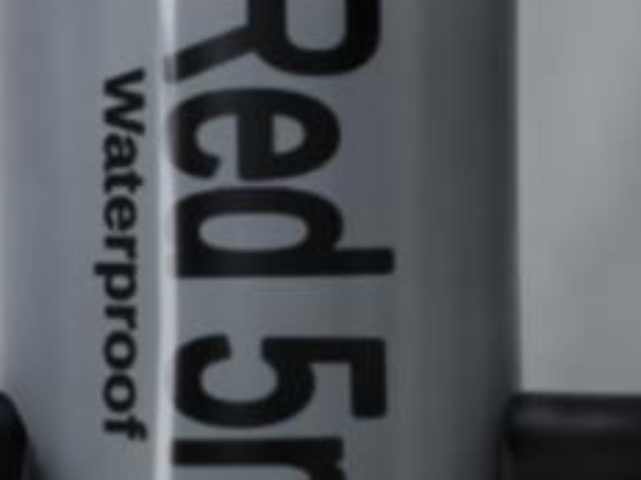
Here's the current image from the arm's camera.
The distance from the camera to point (129, 317) is nine centimetres.
Depth-wise, point (534, 117) exceeds point (314, 392) by seven centimetres.
In camera coordinates, point (303, 245) has a depth of nine centimetres.
The z-distance from the camera to point (334, 184) is nine centimetres.
The camera sees point (345, 131) at a depth of nine centimetres.
The distance between the lens and point (84, 151) is nine centimetres.
